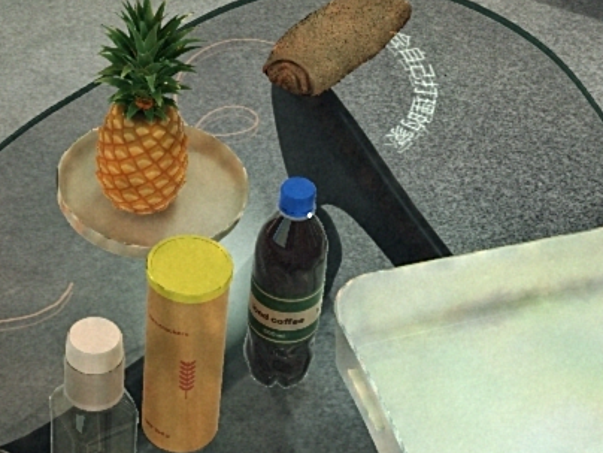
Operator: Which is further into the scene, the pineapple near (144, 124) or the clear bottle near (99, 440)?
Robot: The pineapple.
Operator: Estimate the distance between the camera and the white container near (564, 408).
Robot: ~1.6m.
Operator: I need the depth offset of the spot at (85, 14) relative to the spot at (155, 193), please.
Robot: ~0.9m.
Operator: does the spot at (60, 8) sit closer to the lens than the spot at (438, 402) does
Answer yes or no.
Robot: No.
